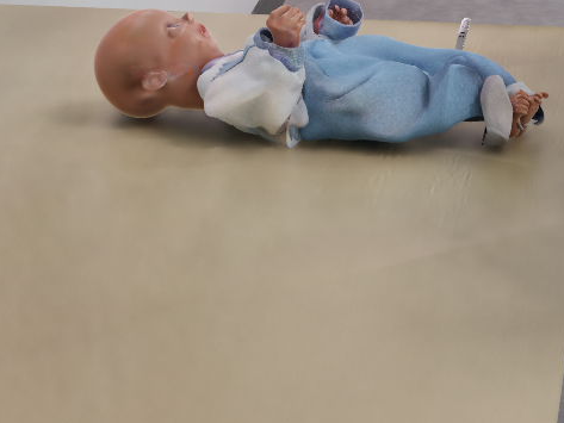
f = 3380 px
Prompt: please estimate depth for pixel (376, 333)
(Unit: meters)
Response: 2.93

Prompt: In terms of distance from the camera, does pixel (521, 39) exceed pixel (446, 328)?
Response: Yes

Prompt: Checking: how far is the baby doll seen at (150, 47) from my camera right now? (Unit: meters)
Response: 3.51

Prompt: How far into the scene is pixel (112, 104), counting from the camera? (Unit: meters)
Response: 3.54

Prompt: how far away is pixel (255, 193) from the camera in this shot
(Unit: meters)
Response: 3.32

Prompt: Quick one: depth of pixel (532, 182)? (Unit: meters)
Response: 3.36

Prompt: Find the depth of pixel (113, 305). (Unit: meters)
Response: 2.99

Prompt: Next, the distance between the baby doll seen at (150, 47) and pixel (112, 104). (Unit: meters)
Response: 0.08

